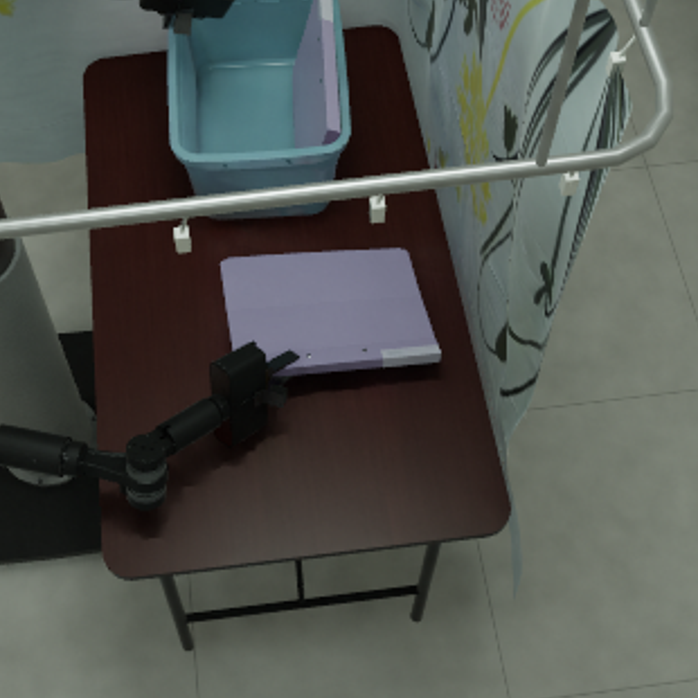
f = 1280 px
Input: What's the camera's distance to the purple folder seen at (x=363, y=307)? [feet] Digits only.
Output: 6.8
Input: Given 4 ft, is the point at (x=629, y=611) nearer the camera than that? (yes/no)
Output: No
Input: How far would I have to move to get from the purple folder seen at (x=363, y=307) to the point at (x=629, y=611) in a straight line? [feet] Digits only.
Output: 3.3
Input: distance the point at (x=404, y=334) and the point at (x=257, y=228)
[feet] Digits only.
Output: 1.1
